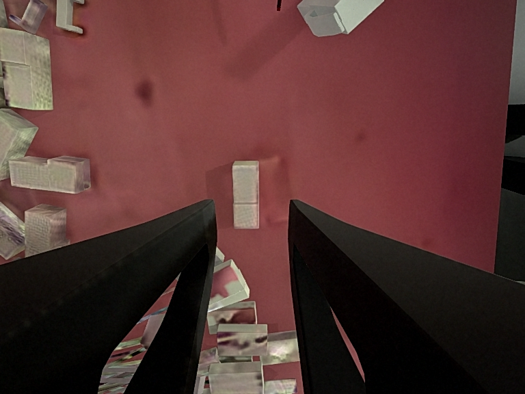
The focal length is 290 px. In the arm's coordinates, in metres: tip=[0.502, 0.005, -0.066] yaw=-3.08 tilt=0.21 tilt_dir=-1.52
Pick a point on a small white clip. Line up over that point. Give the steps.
Small white clip: pixel (65, 5)
Spot straight below the gripper: (254, 198)
Offset right in the image: about -0.062 m
Offset up in the image: about 0.065 m
Image right, in the arm's axes = (cos(yaw), sin(yaw)) = (cos(-3.08), sin(-3.08)) = (-0.998, -0.062)
Image up, in the arm's axes = (-sin(yaw), cos(yaw)) = (0.062, -0.998)
Move = offset right * image right + offset up * image up = -0.062 * (-0.998, -0.062) + 0.065 * (0.062, -0.998) = (0.066, -0.061) m
New position = tip + move = (0.502, 0.005) + (0.066, -0.061) = (0.568, -0.056) m
Distance to move = sqrt(0.066^2 + (-0.061)^2) = 0.090 m
Lined up already (within 0.02 m)? 0.090 >= 0.02, so no
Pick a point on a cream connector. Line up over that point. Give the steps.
Cream connector: pixel (248, 215)
Spot straight below the gripper: (254, 198)
Offset right in the image: about -0.002 m
Offset up in the image: about -0.007 m
Image right, in the arm's axes = (cos(yaw), sin(yaw)) = (cos(-3.08), sin(-3.08)) = (-0.998, -0.062)
Image up, in the arm's axes = (-sin(yaw), cos(yaw)) = (0.062, -0.998)
Move = offset right * image right + offset up * image up = -0.002 * (-0.998, -0.062) + (-0.007) * (0.062, -0.998) = (0.002, 0.007) m
New position = tip + move = (0.502, 0.005) + (0.002, 0.007) = (0.504, 0.012) m
Distance to move = sqrt(0.002^2 + 0.007^2) = 0.007 m
Lined up already (within 0.02 m)? 0.007 < 0.02, so yes
